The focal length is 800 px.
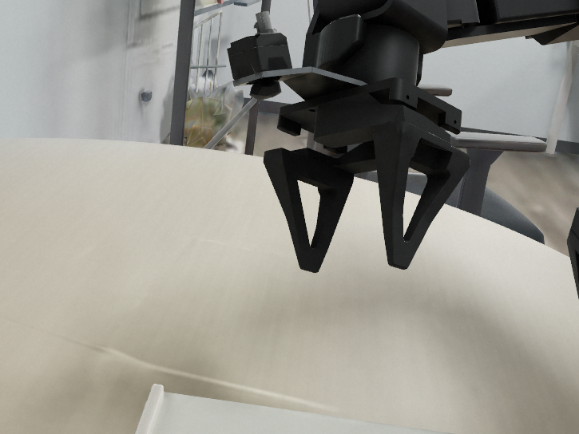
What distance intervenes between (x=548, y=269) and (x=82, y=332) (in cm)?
53.1

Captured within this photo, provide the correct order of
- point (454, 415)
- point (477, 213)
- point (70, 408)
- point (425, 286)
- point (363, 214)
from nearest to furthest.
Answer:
point (70, 408) < point (454, 415) < point (425, 286) < point (363, 214) < point (477, 213)

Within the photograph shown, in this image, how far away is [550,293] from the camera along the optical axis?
2.732 feet

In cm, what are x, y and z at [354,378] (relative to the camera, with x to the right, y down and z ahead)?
(4.9, 12.4, 61.2)

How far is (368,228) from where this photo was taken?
3.088 ft

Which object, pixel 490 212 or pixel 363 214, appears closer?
pixel 363 214

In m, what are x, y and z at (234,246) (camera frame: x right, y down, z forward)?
(-0.057, 0.030, 0.830)

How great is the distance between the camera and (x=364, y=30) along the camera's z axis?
0.48 m

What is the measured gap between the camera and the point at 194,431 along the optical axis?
1.303 feet

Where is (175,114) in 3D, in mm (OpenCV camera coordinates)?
(-297, -267, 2081)

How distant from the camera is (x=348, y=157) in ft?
1.73

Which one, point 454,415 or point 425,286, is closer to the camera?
point 454,415

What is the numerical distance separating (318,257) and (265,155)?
0.240ft

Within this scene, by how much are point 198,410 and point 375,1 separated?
0.865ft

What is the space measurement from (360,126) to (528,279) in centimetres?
47.3

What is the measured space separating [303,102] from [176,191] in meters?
0.49

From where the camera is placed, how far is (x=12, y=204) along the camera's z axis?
2.791 ft

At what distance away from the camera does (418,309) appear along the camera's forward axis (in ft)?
2.46

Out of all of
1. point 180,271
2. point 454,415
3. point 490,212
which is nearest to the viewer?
point 454,415

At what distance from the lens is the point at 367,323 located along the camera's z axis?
70.5 cm

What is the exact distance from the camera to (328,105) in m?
0.48

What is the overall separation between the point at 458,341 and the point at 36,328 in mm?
352

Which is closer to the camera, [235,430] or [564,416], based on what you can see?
[235,430]
